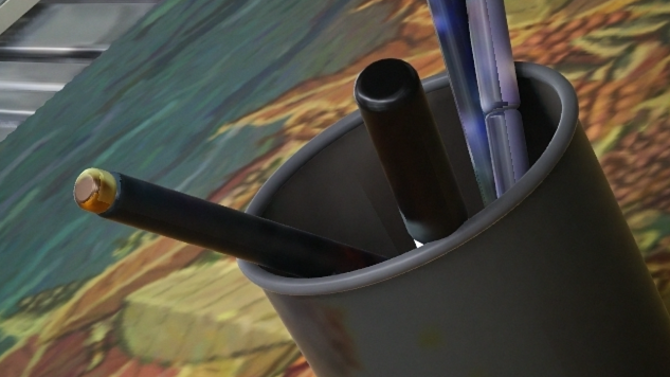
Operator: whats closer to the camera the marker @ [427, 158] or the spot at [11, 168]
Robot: Pretty sure it's the marker @ [427, 158].
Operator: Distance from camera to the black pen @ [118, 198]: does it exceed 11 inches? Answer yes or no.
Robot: Yes
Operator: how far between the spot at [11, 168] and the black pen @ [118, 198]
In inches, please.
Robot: approx 15.4 inches
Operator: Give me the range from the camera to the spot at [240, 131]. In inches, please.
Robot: Roughly 33.6 inches.
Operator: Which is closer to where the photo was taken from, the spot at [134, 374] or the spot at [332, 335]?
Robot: The nearer one is the spot at [332, 335].
